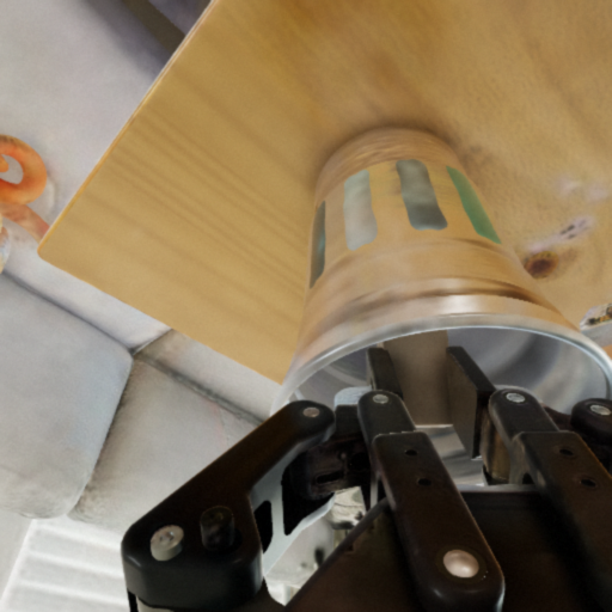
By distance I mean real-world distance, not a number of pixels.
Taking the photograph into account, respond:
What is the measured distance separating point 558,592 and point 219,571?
51 mm

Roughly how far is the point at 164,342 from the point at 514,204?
1068 mm

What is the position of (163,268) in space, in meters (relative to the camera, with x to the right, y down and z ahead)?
(-0.079, -0.021, 0.260)

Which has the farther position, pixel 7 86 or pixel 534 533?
pixel 7 86

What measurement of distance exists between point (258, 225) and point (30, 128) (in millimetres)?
746

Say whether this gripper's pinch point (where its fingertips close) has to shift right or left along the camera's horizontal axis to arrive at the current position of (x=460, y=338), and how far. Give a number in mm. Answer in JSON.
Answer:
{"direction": "right", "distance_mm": 27}

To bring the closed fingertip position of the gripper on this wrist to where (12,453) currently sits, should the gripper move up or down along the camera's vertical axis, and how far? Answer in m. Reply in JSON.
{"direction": "down", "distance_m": 0.256}

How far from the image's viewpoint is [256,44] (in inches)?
6.98

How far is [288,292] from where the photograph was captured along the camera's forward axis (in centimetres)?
27.4

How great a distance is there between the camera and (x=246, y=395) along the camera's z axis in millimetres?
1327

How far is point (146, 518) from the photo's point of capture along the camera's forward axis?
8.3 cm

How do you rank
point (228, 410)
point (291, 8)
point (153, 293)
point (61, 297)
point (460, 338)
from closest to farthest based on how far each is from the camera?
1. point (291, 8)
2. point (460, 338)
3. point (153, 293)
4. point (61, 297)
5. point (228, 410)

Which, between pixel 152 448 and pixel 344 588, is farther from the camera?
pixel 152 448

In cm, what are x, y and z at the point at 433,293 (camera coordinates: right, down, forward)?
(3.2, -0.3, 11.8)

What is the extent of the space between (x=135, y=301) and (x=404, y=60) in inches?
7.64

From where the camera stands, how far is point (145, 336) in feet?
3.810

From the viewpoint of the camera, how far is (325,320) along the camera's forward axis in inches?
5.16

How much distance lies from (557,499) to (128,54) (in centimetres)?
85.7

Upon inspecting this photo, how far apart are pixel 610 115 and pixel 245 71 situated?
0.501 feet

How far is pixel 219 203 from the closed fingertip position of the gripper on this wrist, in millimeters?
125

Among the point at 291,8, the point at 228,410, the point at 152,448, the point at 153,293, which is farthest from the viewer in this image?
the point at 228,410

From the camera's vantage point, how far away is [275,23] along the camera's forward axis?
6.77 inches

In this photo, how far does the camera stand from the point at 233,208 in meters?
0.231

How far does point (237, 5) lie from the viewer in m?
0.168

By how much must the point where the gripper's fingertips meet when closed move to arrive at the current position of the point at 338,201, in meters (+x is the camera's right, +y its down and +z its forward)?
(-0.026, -0.062, 0.006)

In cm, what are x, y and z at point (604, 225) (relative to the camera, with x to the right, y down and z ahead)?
(15.2, -4.1, 23.9)

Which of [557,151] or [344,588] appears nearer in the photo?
[344,588]
